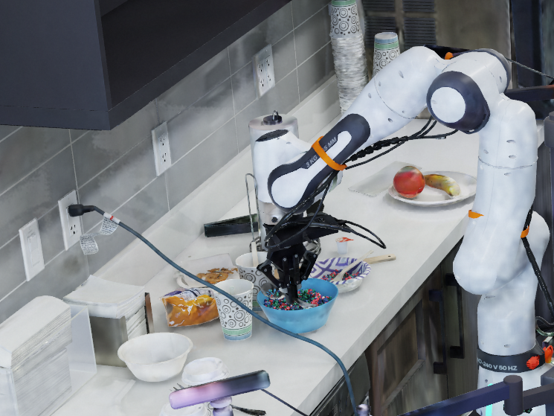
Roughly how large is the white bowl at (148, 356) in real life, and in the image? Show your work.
True span ≈ 13.8 cm
Edges: (119, 357), (186, 357)
Span in the image = 186 - 119 = 67 px
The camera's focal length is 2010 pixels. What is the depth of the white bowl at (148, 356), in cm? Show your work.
Distance = focal length · true span / span in the image = 2010 · 13.8 / 67 = 414.0 cm
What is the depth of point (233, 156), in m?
5.014
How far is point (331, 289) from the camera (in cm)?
433.6
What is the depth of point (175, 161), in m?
4.722
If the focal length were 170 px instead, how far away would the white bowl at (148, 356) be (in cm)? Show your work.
Distance = focal length · true span / span in the image = 170 · 13.8 / 67 = 35.0 cm
